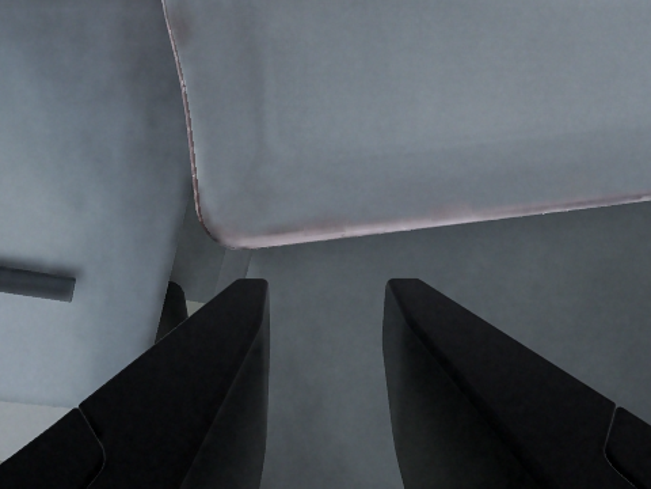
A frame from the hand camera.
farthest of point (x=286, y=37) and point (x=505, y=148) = point (x=505, y=148)
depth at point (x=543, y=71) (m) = 0.182
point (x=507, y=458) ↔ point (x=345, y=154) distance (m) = 0.137
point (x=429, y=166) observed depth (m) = 0.180
